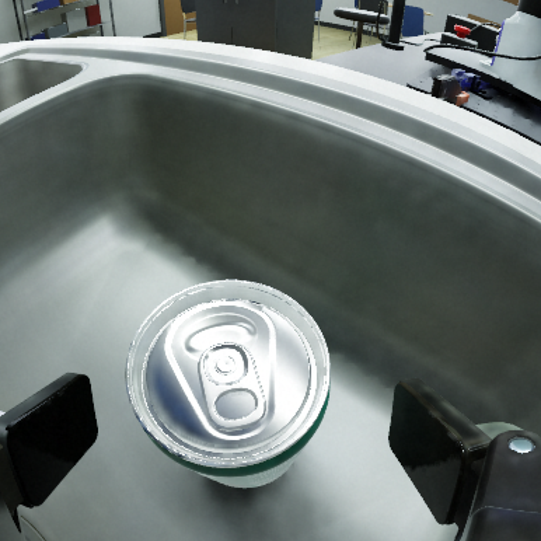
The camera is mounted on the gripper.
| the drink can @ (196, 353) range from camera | 3.4 in |
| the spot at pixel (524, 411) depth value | 5.1 in |
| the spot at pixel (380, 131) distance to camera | 5.2 in |
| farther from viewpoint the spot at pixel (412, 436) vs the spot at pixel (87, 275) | the spot at pixel (87, 275) |
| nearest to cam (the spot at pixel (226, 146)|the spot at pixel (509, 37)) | the spot at pixel (226, 146) |
